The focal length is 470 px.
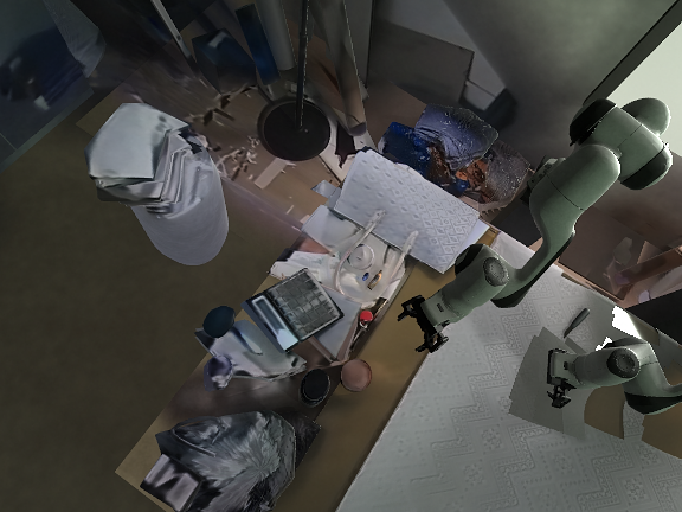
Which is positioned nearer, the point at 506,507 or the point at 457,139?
the point at 506,507

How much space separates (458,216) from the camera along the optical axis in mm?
1528

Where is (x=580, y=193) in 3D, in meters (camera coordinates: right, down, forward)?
(0.486, -0.126, 0.943)

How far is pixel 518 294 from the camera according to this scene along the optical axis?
1099 millimetres

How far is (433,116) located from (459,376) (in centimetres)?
152.3

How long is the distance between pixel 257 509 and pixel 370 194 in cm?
95.0

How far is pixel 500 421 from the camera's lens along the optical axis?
132.2cm

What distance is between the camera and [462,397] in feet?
4.372

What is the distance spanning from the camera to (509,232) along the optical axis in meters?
1.755

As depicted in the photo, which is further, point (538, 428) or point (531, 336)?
point (531, 336)

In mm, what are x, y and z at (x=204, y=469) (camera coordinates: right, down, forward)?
(-328, 513, 1122)

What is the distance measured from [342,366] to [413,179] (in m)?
0.680

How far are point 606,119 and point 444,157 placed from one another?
1503mm

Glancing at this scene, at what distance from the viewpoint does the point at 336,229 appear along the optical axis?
1.478 m

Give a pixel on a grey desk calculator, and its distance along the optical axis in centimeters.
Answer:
[277,314], 124.6 centimeters

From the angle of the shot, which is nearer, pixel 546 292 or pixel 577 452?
pixel 577 452

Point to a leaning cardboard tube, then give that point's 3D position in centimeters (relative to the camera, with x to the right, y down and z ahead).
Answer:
(335, 17), at (-2.4, -106.1, 207.4)

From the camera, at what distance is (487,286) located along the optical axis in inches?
39.94

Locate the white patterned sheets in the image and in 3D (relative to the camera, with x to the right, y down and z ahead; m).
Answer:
(430, 217), at (0.291, -0.125, 1.514)

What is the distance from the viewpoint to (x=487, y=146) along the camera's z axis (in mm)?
2522
